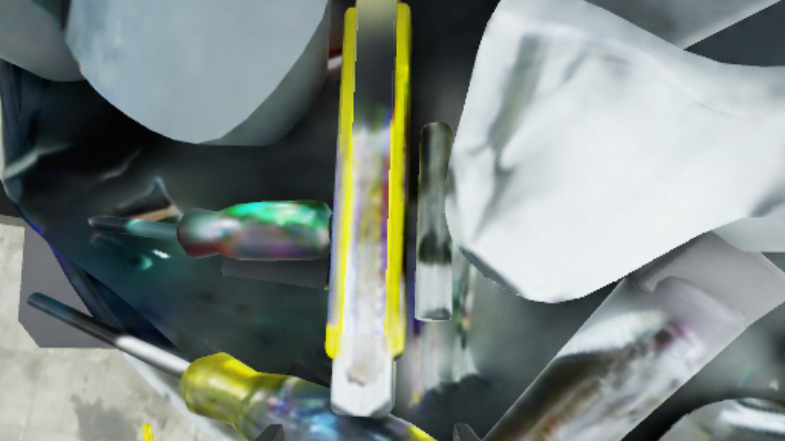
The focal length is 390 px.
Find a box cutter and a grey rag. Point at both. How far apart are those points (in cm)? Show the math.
Box cutter: at (361, 210), depth ≈ 13.3 cm
Grey rag: at (256, 58), depth ≈ 12.6 cm
Offset across the image ≈ 5.9 cm
Depth offset = 13.3 - 12.6 = 0.7 cm
Straight-line distance = sqrt(offset across the image^2 + depth offset^2) = sqrt(5.9^2 + 0.7^2) = 5.9 cm
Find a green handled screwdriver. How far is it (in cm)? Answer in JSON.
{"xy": [265, 227], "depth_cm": 14.6}
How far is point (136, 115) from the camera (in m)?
0.133
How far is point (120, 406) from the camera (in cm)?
107.7
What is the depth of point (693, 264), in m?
0.093
